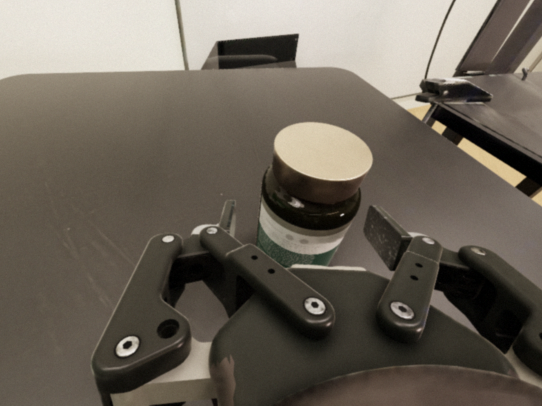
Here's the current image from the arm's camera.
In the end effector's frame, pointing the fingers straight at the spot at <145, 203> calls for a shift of 0.14 meters left and 0.03 meters down.
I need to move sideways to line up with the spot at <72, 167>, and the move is 0.24 meters left.
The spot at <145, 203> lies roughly 0.16 meters from the fingertips.
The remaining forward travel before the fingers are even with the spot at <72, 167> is 0.11 meters.
